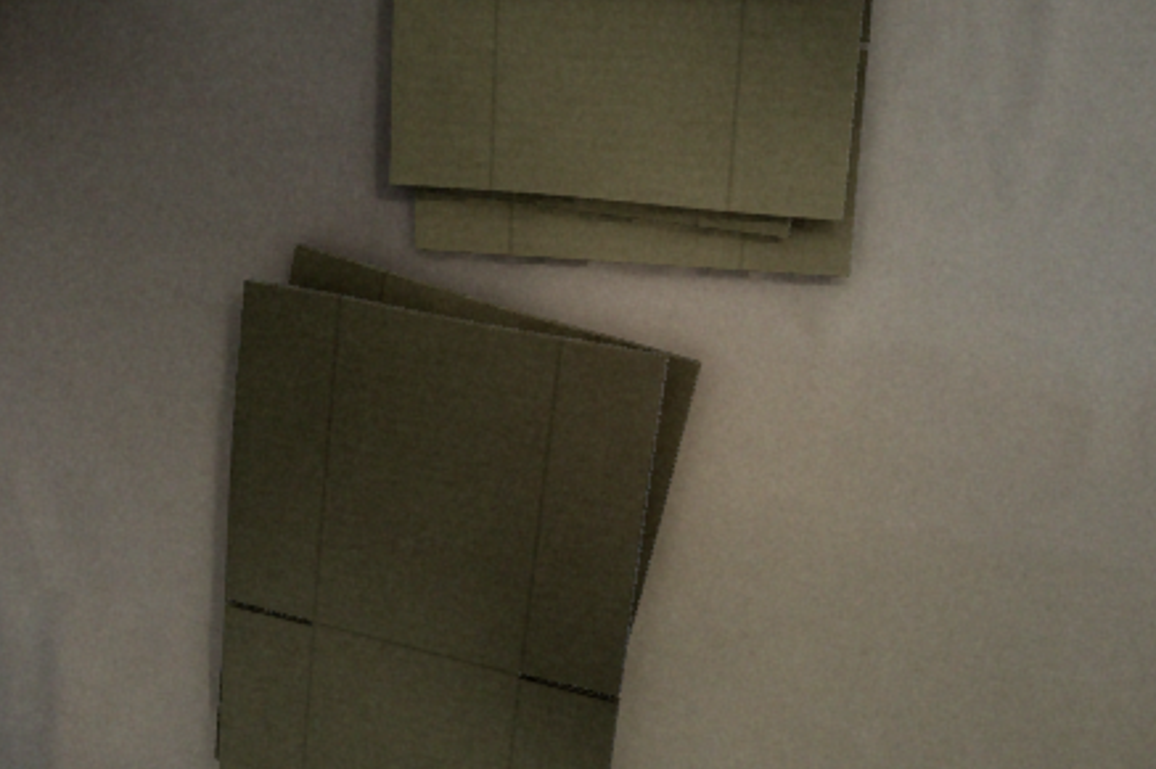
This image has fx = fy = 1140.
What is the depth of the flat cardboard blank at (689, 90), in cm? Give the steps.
Actual size ≈ 21.2 cm
Opposite edges: (391, 73), (853, 100)
Apparent size = sqrt((853 - 391)^2 + (100 - 73)^2) = 463 px
Distance = focal length * actual size / apparent size = 1140 * 21.2 / 463 = 52.2 cm
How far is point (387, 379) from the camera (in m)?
0.542
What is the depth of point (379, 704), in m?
0.577
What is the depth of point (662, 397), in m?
0.534
